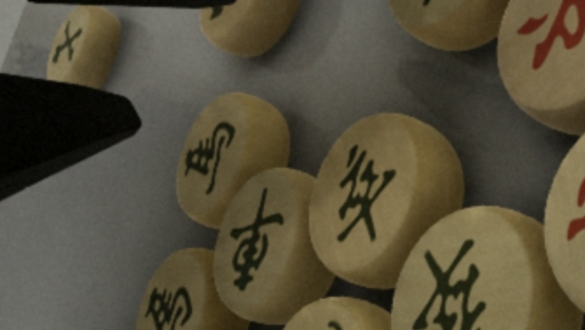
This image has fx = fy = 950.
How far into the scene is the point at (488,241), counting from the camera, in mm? 160
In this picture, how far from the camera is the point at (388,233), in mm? 183
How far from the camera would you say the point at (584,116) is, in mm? 155
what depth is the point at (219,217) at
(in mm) 244
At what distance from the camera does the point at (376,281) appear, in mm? 189
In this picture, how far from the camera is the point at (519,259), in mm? 153
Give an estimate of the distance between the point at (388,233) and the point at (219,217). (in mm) 72
